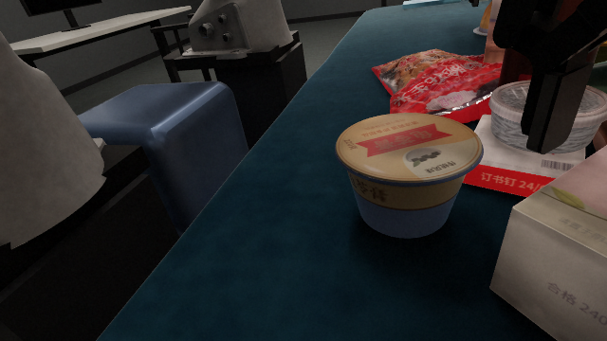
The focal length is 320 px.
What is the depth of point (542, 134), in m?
0.141
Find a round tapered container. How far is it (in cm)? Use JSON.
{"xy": [417, 187], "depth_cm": 15.2}
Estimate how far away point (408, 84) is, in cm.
33.4
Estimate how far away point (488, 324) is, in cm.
13.7
